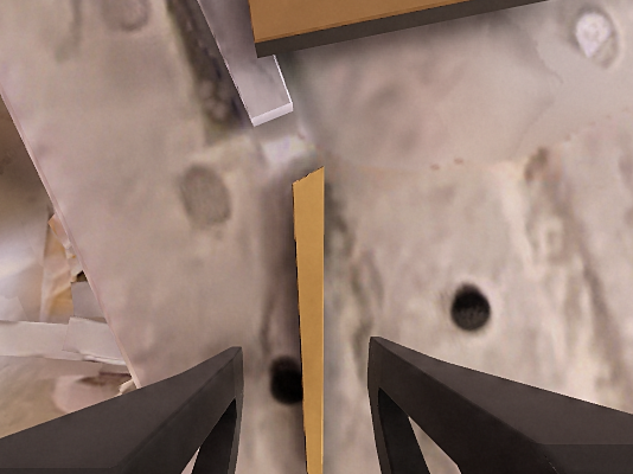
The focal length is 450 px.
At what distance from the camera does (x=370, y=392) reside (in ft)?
0.372

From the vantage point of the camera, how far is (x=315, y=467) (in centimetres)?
13.2

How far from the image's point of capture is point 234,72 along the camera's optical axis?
124mm

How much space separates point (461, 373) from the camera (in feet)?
0.235

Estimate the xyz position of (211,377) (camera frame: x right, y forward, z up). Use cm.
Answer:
(-1.9, 7.9, -2.5)

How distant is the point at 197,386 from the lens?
0.072m

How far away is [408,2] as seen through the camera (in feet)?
0.344

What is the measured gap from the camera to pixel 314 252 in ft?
0.422

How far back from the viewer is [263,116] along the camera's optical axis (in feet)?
0.414

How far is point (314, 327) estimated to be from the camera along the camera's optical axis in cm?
13.0

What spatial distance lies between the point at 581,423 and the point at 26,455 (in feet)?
0.189

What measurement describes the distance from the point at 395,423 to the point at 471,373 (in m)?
0.035

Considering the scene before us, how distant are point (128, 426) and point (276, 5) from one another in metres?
0.091

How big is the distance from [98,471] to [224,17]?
0.115 meters

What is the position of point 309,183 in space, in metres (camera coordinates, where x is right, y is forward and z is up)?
(-0.002, 0.128, 0.015)

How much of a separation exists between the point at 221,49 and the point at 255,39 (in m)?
0.024

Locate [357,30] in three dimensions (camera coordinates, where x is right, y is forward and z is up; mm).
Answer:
(9, 110, 48)

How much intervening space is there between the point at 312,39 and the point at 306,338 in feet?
0.258
